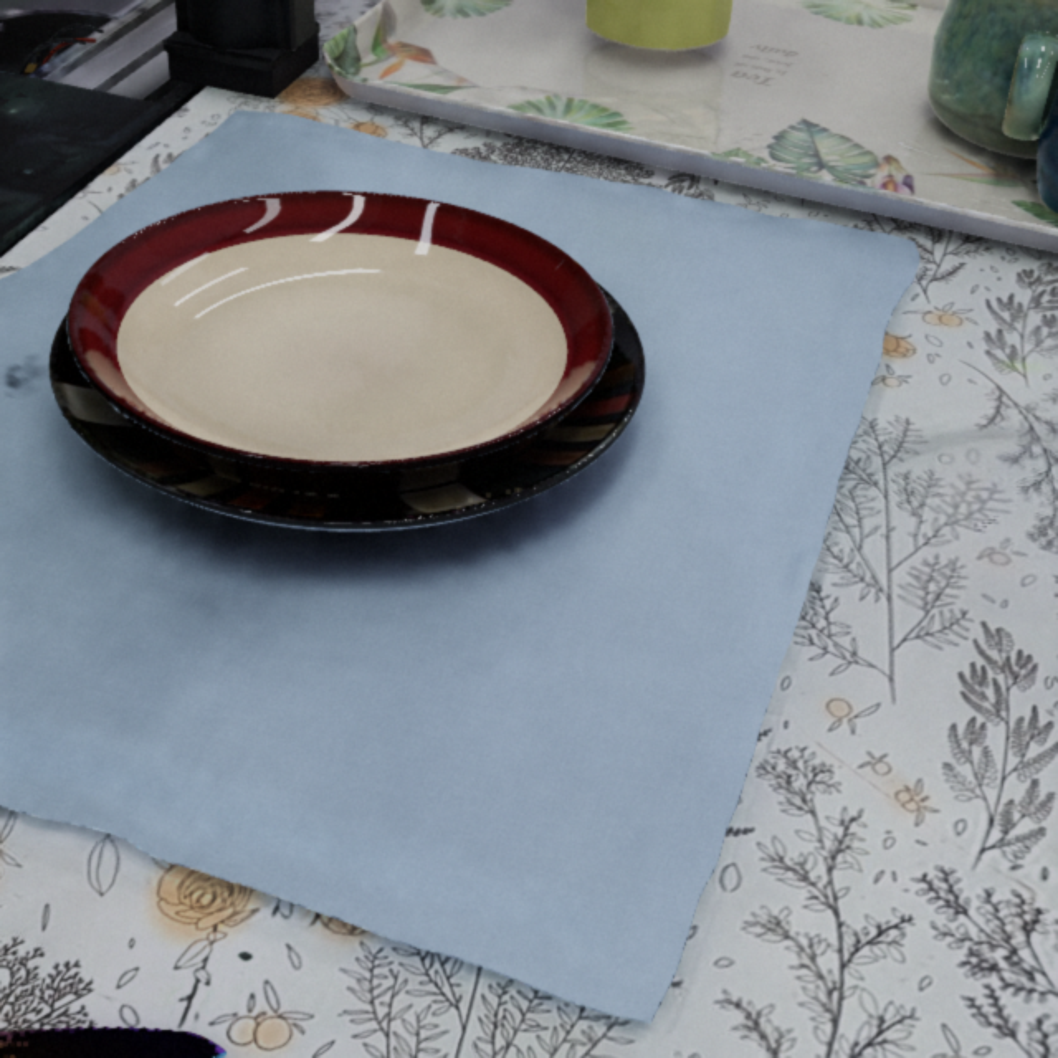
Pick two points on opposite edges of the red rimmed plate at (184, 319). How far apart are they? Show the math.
Actual size: about 20.1 cm
Edge pixels: (68, 342), (613, 342)
Apparent size = 613 - 68 = 545 px
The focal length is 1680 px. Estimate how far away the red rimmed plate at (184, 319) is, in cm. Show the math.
Depth = focal length * actual size / apparent size = 1680 * 20.1 / 545 = 62.0 cm
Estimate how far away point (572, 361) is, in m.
0.638
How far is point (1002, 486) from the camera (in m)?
0.646
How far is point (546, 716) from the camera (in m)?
0.531
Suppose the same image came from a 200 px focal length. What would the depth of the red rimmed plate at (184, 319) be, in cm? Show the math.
Depth = focal length * actual size / apparent size = 200 * 20.1 / 545 = 7.4 cm
